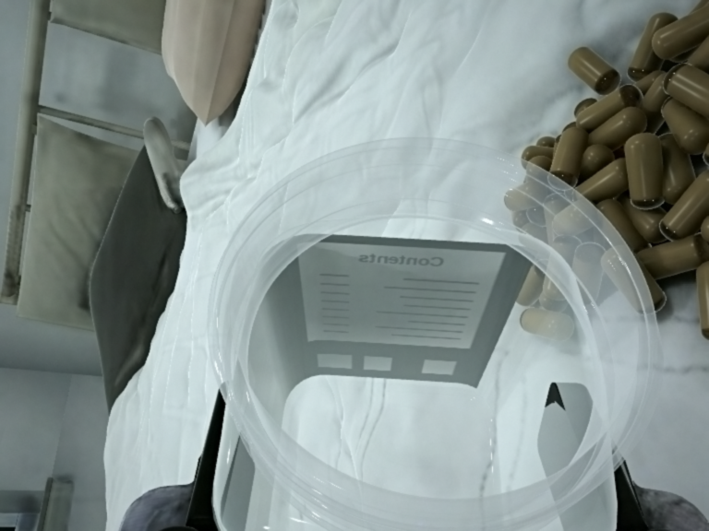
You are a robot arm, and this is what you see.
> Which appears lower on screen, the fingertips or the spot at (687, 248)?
The fingertips.
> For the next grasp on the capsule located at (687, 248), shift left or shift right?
Right.
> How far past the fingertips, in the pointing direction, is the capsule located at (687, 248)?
6.5 cm.
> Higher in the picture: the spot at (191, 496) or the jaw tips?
The jaw tips.
